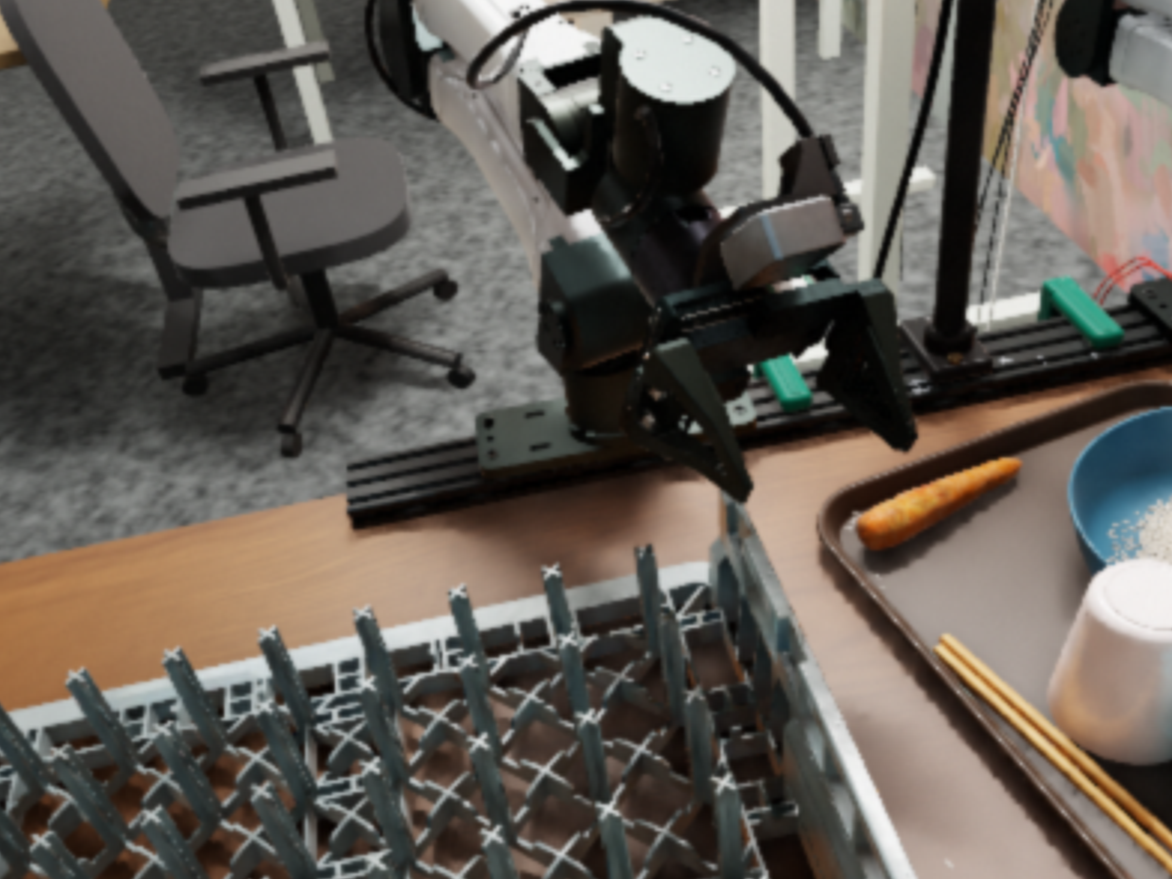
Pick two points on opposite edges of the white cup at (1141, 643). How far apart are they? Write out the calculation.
True size ≈ 10.7 cm
Edge pixels: (1104, 759), (1167, 562)
Size in pixels = √((1167 - 1104)² + (759 - 562)²) = 207 px
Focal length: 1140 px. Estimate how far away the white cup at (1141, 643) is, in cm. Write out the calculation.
Depth = focal length · true size / size in pixels = 1140 · 10.7 / 207 = 58.9 cm
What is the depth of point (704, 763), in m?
0.579
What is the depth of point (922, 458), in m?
0.766
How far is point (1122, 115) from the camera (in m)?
2.114
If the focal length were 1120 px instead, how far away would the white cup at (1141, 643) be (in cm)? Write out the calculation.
Depth = focal length · true size / size in pixels = 1120 · 10.7 / 207 = 57.9 cm
